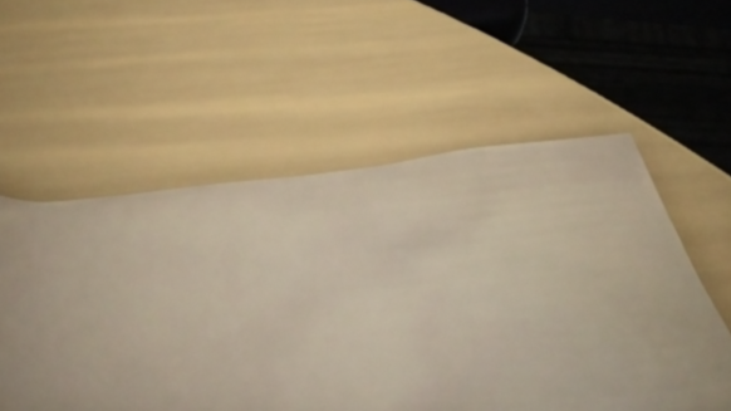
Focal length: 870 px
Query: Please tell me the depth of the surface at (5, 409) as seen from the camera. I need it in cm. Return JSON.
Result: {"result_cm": 17}
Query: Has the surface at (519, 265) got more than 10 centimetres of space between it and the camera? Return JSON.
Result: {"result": true}
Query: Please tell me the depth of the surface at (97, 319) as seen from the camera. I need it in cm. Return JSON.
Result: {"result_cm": 18}
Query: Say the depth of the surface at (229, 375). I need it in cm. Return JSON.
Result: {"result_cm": 18}
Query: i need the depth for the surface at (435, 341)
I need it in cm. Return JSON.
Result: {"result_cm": 18}
